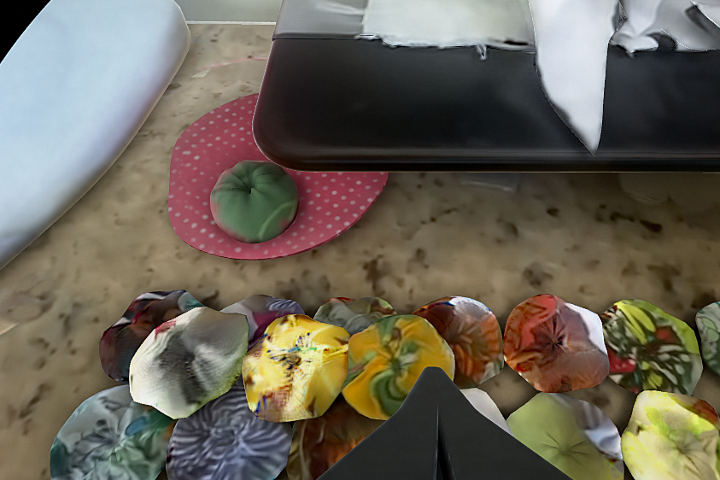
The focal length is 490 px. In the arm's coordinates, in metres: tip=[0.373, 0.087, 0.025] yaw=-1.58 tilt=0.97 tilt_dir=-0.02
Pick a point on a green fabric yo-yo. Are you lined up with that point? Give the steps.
Green fabric yo-yo: pixel (253, 209)
Where the gripper would land if it went straight down: (429, 419)
Gap right in the image: about -0.069 m
Gap up in the image: about 0.078 m
Image right, in the arm's axes = (cos(yaw), sin(yaw)) = (cos(-1.58), sin(-1.58)) = (-0.009, -1.000)
Image up, in the arm's axes = (-sin(yaw), cos(yaw)) = (1.000, -0.009)
Move = gap right * image right + gap up * image up = -0.069 * (-0.009, -1.000) + 0.078 * (1.000, -0.009) = (0.079, 0.068) m
Target = tip + move = (0.373, 0.087) + (0.079, 0.068) = (0.452, 0.155) m
Length of the move = sqrt(0.079^2 + 0.068^2) = 0.104 m
Lined up (within 0.02 m)? 0.104 >= 0.02, so no
